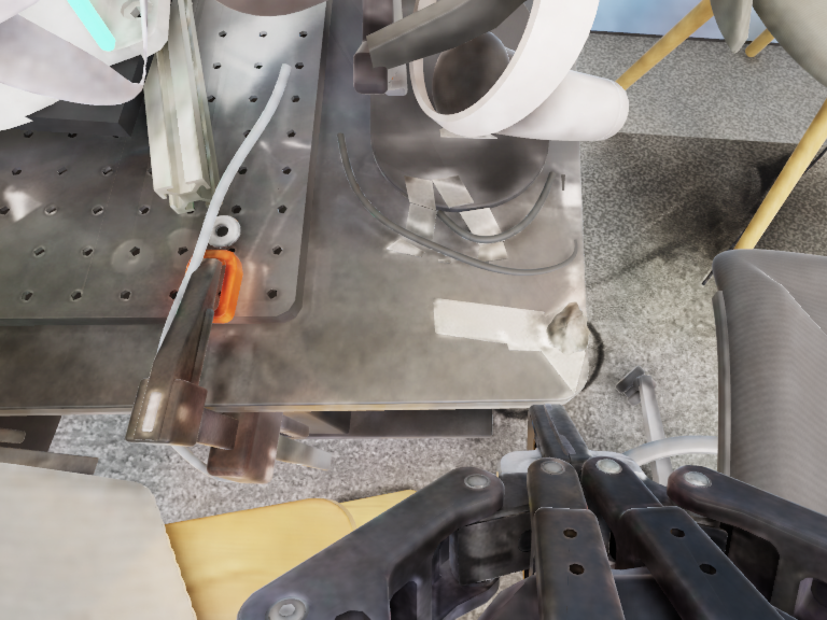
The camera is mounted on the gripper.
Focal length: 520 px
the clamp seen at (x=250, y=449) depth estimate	30.2 centimeters
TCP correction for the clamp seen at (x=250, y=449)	Left by 14.5 centimeters and down by 7.0 centimeters
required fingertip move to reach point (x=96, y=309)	Left by 21.3 centimeters, up by 1.5 centimeters and forward by 12.1 centimeters
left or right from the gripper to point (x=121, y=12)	Left
